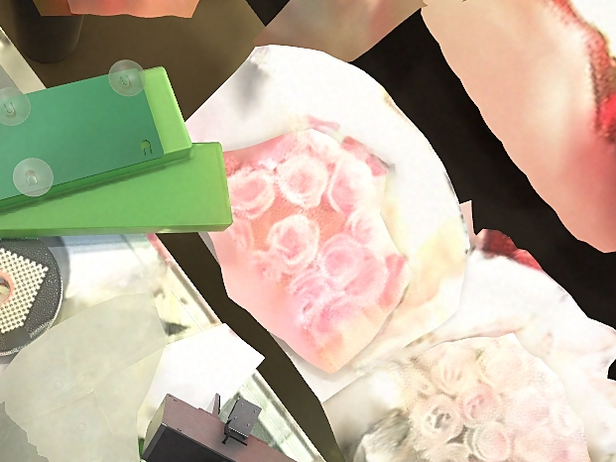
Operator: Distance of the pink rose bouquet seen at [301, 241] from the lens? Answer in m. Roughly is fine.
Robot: 1.5 m.
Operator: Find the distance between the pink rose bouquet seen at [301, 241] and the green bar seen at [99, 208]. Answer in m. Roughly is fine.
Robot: 0.3 m.
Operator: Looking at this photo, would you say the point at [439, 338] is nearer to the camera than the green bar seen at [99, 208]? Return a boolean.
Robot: False
